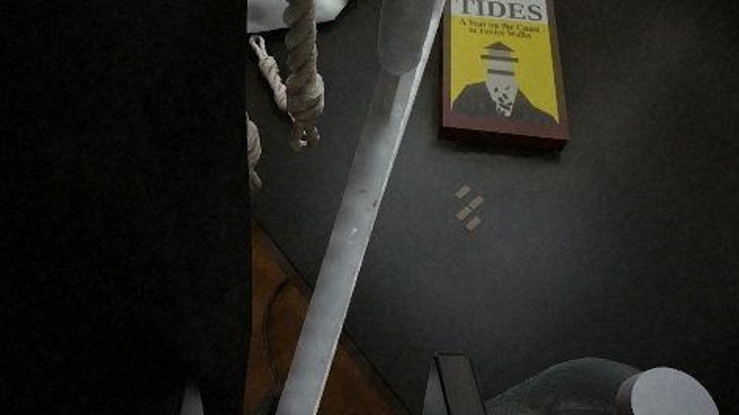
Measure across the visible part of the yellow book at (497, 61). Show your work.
Physical span ≈ 10.8 cm
Edges: (438, 61), (560, 63)
Span in pixels = √((560 - 438)² + (63 - 61)²) = 122 px
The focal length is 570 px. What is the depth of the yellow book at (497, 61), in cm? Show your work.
Depth = focal length · physical span / span in pixels = 570 · 10.8 / 122 = 50.5 cm
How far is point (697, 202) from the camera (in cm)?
46.1
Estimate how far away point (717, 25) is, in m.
0.554
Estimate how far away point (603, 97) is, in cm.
51.2
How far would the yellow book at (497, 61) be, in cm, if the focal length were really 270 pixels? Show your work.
Depth = focal length · physical span / span in pixels = 270 · 10.8 / 122 = 23.9 cm
